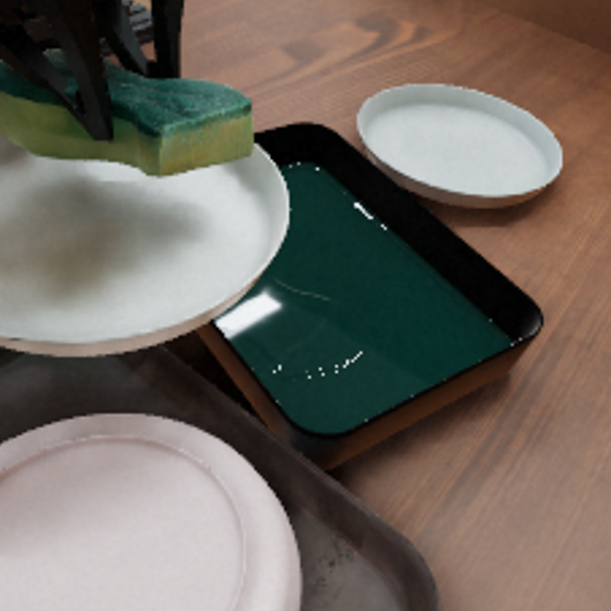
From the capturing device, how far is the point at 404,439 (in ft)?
1.492

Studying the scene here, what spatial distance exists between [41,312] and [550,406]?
0.300m

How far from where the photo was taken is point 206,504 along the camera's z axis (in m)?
0.388

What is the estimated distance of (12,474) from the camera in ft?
1.286

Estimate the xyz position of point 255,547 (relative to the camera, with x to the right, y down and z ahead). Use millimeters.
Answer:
(-21, 109, 373)

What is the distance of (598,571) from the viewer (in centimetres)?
40.3

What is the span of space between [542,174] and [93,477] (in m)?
0.459

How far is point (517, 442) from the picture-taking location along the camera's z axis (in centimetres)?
46.0

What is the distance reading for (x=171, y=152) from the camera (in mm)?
349

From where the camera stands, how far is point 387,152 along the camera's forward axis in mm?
669

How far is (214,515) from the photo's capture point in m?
0.385

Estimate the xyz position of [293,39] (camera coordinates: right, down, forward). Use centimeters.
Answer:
(-1.1, -29.0, 82.9)

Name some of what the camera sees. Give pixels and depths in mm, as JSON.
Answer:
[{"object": "green sponge", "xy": [182, 120], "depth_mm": 351}]

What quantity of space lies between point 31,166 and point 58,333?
0.127 m
